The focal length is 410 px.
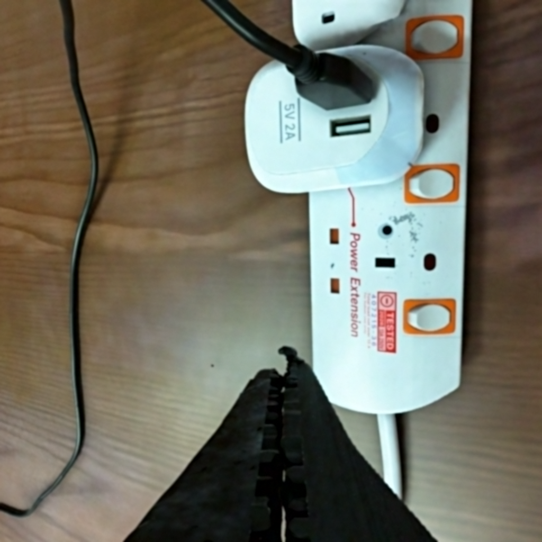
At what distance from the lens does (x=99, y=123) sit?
26.2cm

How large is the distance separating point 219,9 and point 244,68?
0.427 ft

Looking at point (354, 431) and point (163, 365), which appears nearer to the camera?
point (354, 431)

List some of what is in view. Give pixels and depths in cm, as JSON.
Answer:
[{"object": "black cable", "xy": [80, 100], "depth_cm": 21.4}, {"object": "black plug", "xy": [340, 87], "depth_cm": 11.3}]

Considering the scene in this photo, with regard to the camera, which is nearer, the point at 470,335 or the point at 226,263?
the point at 470,335

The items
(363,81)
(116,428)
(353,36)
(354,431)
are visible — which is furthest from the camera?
(116,428)

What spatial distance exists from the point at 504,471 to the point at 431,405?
4.2 cm

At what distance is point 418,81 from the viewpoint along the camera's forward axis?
0.131m

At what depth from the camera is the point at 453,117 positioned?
0.512 feet

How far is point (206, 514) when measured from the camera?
46 millimetres

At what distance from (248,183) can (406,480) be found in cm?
17.6

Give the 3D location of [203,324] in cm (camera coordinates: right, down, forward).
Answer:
(-4.2, 3.3, 24.9)

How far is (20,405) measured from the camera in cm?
34.4

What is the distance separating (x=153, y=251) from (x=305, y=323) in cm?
10.9

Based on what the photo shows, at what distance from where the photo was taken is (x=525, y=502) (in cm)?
18.5

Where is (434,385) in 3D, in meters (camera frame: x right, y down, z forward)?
(0.069, 0.048, 0.171)

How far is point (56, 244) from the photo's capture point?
0.296 meters

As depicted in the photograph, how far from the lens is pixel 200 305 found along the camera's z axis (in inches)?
9.76
